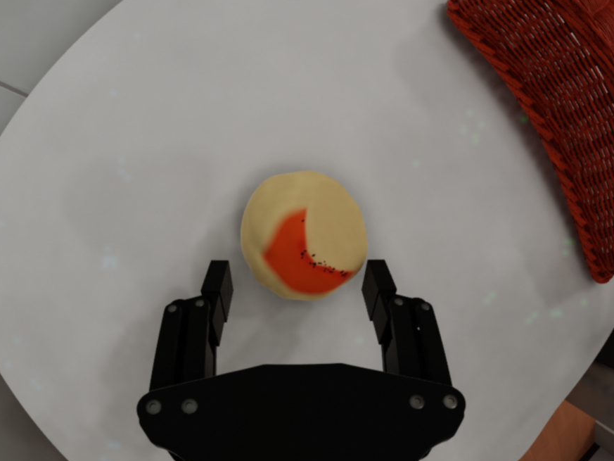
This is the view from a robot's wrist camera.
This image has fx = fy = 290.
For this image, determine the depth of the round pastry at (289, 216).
0.108 metres
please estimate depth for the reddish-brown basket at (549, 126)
0.140 metres
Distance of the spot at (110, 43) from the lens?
0.149 metres
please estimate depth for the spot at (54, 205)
0.151 metres
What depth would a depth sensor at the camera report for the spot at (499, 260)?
0.170 metres
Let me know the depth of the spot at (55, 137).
0.149 metres
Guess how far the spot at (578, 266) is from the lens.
0.176 metres
